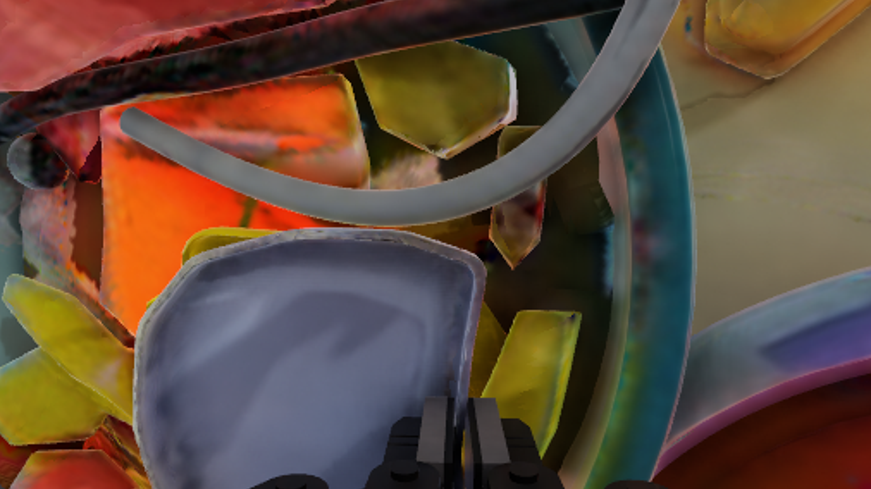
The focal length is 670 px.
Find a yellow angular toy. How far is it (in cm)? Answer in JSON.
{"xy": [52, 400], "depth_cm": 29.7}
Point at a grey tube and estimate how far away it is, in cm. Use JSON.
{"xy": [457, 200], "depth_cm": 18.5}
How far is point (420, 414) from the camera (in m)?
0.16
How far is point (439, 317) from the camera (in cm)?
15.4
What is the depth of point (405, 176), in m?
0.24
